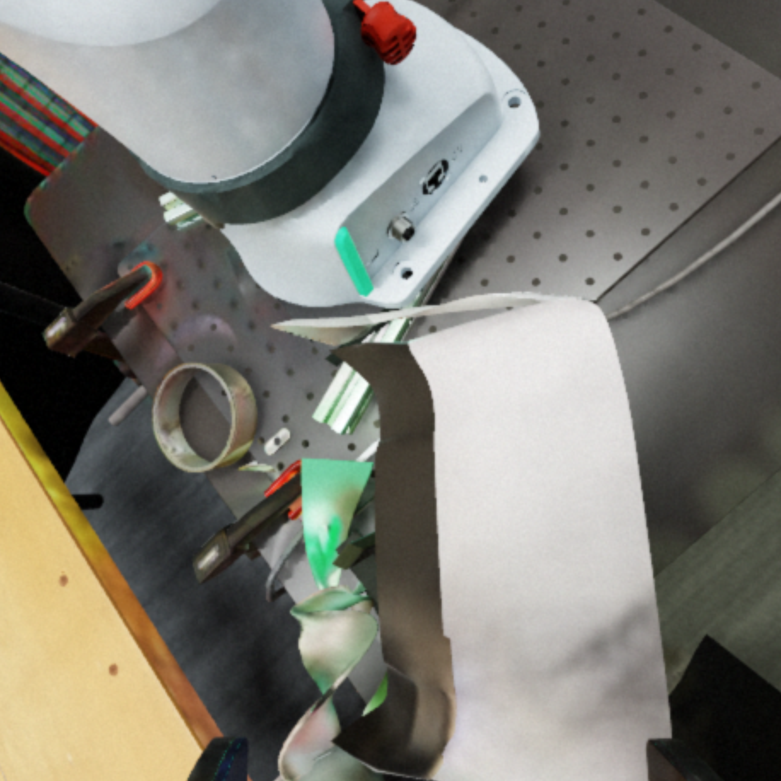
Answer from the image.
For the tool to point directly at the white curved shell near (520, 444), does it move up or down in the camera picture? up
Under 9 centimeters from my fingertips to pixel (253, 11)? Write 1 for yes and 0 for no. 0
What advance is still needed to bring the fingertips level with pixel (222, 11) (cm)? 1.7 centimeters
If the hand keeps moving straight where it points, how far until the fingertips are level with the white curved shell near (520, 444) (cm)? 2.8 centimeters
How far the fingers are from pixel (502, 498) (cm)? 6.7 centimeters
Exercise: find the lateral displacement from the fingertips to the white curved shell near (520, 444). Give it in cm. right by 3.0 centimeters
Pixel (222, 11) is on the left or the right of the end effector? left
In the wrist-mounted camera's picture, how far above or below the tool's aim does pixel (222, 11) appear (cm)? up by 20.9 centimeters
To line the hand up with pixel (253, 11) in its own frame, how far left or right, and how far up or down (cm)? left by 5.6 centimeters, then up by 21.6 centimeters
